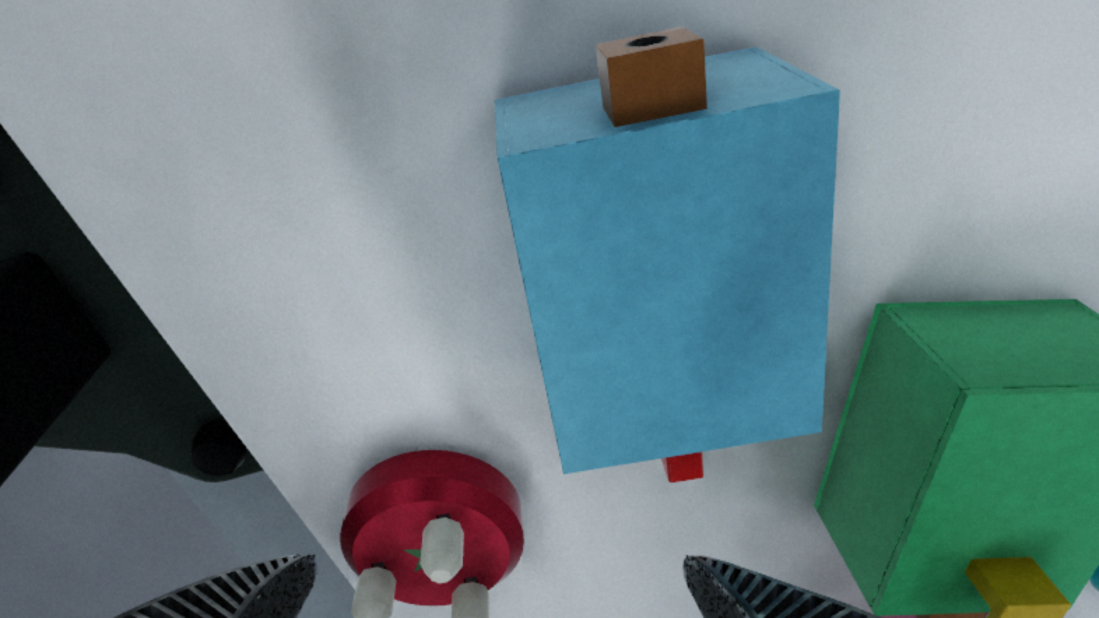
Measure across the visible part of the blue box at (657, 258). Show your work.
True size ~ 7.9 cm
Edge pixels: (524, 286), (833, 222)
Size in the image = sqrt((833 - 524)**2 + (286 - 222)**2) = 316 px
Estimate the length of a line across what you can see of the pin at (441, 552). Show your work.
True size ~ 2.3 cm
Edge pixels: (440, 582), (443, 514)
Size in the image = sqrt((443 - 440)**2 + (582 - 514)**2) = 68 px
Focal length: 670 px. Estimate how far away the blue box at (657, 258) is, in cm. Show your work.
Depth = focal length * true size / size in the image = 670 * 7.9 / 316 = 16.8 cm
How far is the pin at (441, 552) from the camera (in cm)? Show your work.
Depth = focal length * true size / size in the image = 670 * 2.3 / 68 = 22.7 cm
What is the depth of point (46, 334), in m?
0.713
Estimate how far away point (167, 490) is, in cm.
134.1
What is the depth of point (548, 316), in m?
0.179
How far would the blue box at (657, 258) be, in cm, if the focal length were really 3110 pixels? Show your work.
Depth = focal length * true size / size in the image = 3110 * 7.9 / 316 = 77.8 cm
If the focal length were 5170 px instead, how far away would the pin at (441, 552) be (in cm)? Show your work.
Depth = focal length * true size / size in the image = 5170 * 2.3 / 68 = 174.9 cm
